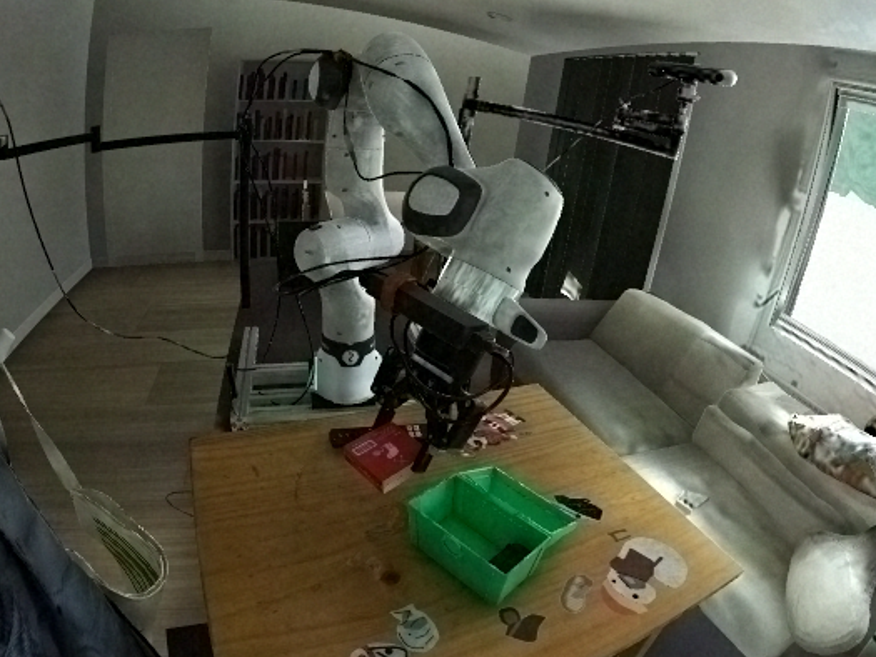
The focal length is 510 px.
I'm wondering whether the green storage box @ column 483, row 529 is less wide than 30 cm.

Yes.

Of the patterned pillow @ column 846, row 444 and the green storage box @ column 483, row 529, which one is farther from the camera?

The patterned pillow.

